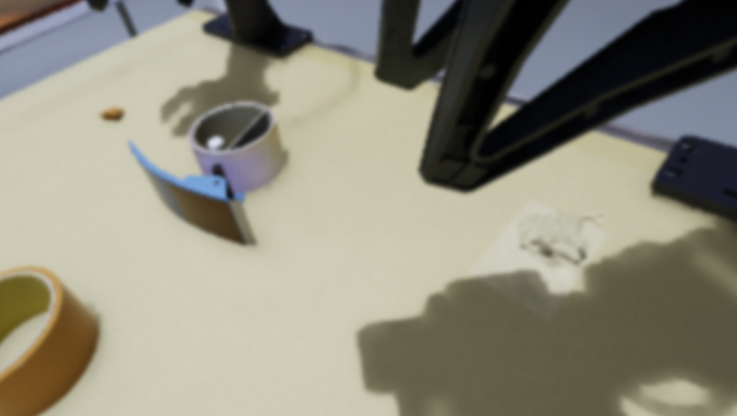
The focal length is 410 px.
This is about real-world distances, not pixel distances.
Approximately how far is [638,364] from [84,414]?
1.086ft

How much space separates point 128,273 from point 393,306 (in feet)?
0.701

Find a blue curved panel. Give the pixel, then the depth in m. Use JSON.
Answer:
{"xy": [216, 197], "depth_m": 0.287}

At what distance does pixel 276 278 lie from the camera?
0.992ft

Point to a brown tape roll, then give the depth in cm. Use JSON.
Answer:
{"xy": [38, 389], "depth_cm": 22.4}

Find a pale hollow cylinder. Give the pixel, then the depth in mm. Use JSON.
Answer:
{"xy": [257, 174], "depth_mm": 356}

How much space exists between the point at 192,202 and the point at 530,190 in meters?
0.271

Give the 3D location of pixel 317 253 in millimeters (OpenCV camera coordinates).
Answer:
(-43, 35, 318)

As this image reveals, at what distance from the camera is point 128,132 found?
17.61 inches

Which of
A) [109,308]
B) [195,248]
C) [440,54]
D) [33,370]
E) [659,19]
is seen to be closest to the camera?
[659,19]

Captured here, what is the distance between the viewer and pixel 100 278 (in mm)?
305

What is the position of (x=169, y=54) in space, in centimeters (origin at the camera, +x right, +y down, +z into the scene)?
(-31.3, -23.9, 58.8)

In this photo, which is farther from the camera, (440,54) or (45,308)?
(45,308)

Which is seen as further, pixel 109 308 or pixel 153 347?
pixel 109 308

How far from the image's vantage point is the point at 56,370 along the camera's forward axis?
23.1 cm

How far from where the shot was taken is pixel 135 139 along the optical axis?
1.433ft

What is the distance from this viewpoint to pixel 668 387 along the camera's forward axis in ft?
0.822

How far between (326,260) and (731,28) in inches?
10.44

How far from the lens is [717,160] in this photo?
349mm

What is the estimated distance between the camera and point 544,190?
354 millimetres
